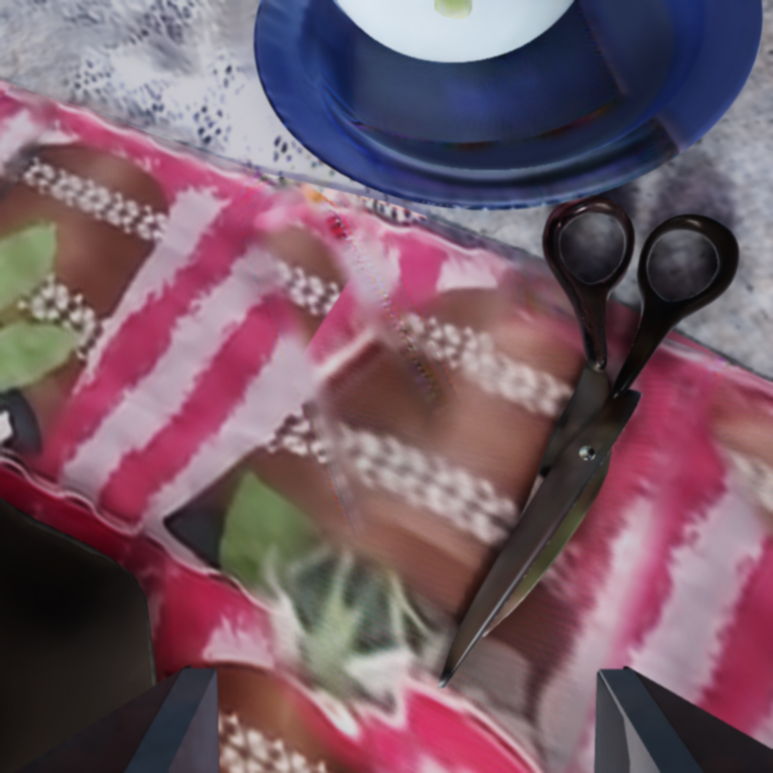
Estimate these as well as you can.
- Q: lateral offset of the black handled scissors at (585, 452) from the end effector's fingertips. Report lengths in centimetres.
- Roughly 6.0cm to the right for the black handled scissors at (585, 452).
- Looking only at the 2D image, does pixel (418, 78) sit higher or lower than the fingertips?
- Pixel (418, 78) is higher in the 2D image.
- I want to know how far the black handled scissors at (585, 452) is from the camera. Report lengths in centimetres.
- The black handled scissors at (585, 452) sit about 25.7cm away.
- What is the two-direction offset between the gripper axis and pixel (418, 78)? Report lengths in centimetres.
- The sideways and vertical offset from the gripper's axis to pixel (418, 78) is 1.0cm to the right and 17.4cm up.
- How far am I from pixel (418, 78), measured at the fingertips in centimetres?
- 26.7cm from the fingertips.
